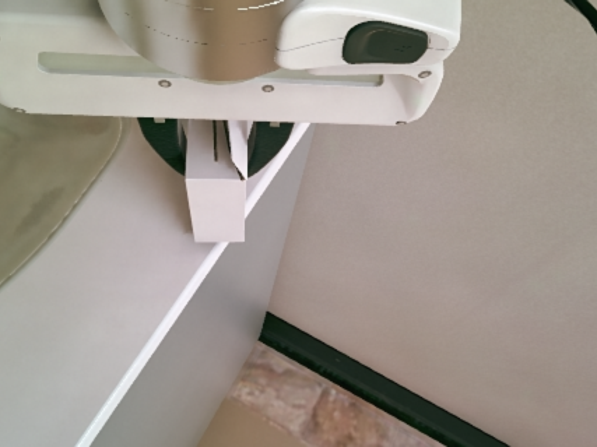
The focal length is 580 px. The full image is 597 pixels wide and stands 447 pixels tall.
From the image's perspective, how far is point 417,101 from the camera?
26.4 centimetres

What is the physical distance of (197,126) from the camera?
13.59 inches

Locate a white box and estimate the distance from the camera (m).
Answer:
[207,201], 0.354 m

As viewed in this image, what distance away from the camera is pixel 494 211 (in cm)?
54.8

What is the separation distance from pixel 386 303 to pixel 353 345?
0.247 metres

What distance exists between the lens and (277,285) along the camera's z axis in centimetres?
100.0

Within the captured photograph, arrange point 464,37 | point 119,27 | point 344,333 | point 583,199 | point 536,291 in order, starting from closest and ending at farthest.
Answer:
1. point 119,27
2. point 464,37
3. point 583,199
4. point 536,291
5. point 344,333

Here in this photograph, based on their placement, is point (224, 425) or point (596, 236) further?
point (224, 425)

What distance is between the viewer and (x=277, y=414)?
1.216 metres

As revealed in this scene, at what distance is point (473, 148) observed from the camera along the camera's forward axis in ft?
1.621

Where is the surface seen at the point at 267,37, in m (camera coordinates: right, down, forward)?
(-0.010, -0.059, 0.185)

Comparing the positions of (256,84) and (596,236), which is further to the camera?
(596,236)

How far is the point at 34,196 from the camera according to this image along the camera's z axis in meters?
0.526

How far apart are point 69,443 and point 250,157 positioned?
203mm

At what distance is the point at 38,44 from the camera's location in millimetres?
223

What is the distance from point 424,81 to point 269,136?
10.2 cm

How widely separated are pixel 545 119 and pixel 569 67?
5.2cm

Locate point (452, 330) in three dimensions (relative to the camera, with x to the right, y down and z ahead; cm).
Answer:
(21.2, 14.8, 80.3)
